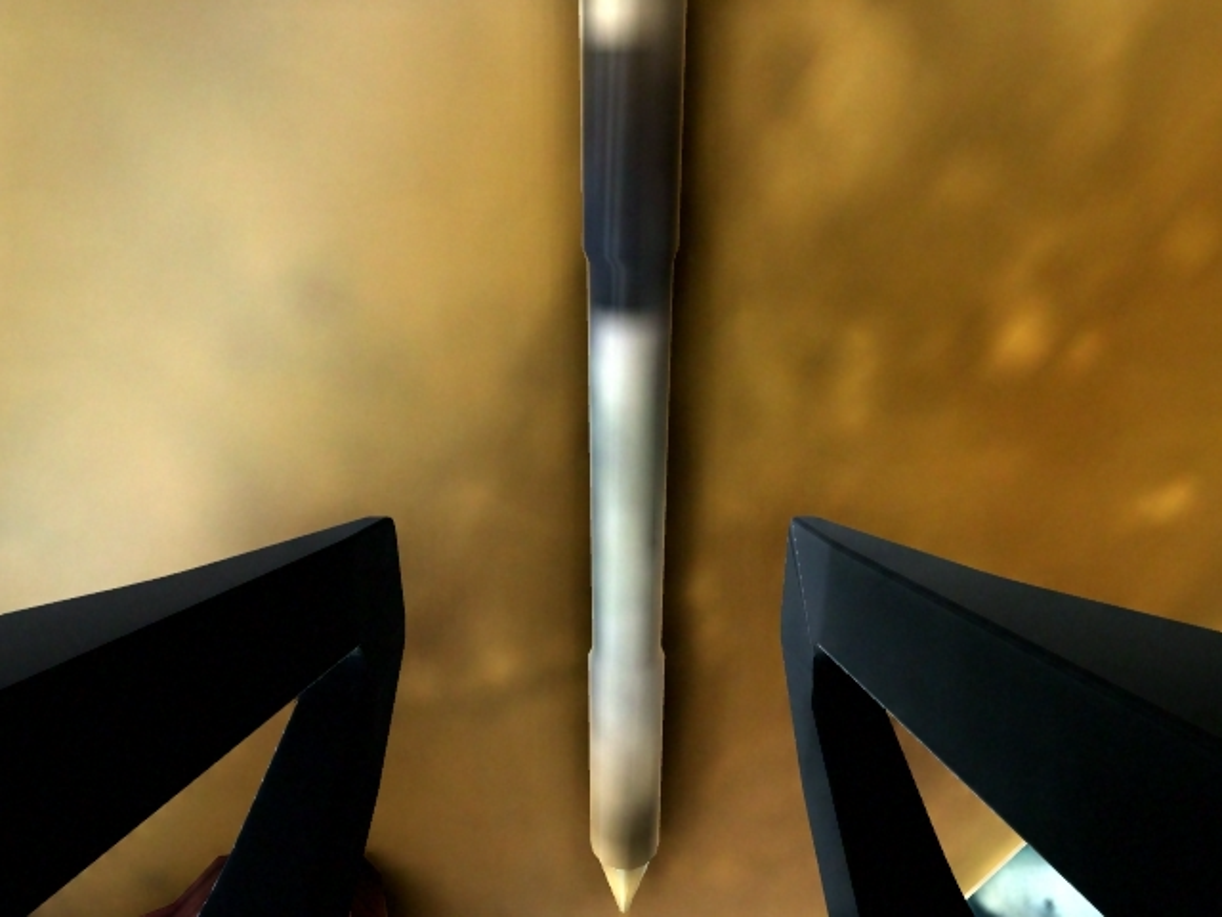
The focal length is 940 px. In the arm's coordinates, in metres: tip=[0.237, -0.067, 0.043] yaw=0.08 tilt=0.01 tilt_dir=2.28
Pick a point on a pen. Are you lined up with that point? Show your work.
Pen: pixel (650, 56)
Spot straight below the gripper: (595, 515)
Gap right in the image ≈ 0.005 m
Gap up in the image ≈ 0.049 m
Image right, in the arm's axes = (cos(yaw), sin(yaw)) = (cos(0.08), sin(0.08)) = (0.997, 0.080)
Image up, in the arm's axes = (-sin(yaw), cos(yaw)) = (-0.080, 0.997)
Move = gap right × image right + gap up × image up = 0.005 × (0.997, 0.080) + 0.049 × (-0.080, 0.997) = (0.001, 0.049) m
New position = tip + move = (0.237, -0.067) + (0.001, 0.049) = (0.238, -0.018) m
Length of the move = √(0.001² + 0.049²) = 0.049 m
Lined up (within 0.02 m)? 0.049 ≥ 0.02, so no
